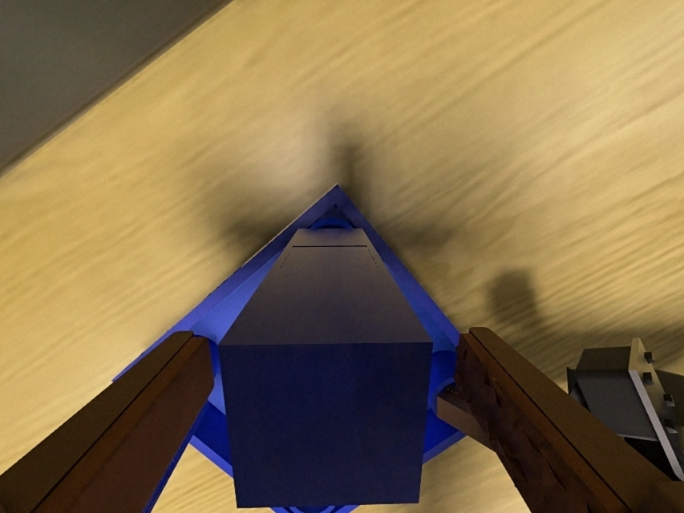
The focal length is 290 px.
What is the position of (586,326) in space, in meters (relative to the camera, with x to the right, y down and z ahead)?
(0.159, 0.046, 0.192)

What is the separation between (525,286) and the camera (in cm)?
18.4

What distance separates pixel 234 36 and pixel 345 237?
0.392 ft

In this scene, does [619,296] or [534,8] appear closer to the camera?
[534,8]

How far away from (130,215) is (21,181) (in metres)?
0.058

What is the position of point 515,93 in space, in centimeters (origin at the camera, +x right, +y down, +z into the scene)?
(9.1, -8.6, 15.6)

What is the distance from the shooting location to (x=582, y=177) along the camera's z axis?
0.551 feet

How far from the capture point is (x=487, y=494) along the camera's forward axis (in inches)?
8.91

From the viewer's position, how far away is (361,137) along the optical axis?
0.520 ft

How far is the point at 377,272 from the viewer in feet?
0.231

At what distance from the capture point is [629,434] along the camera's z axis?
10.1 cm

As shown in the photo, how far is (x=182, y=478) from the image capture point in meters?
0.213

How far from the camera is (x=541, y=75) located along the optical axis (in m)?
0.154

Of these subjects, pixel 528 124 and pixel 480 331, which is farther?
pixel 528 124

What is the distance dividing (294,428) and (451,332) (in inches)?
5.17

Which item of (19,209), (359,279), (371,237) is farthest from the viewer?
(19,209)

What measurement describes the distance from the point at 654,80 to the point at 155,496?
0.305 meters
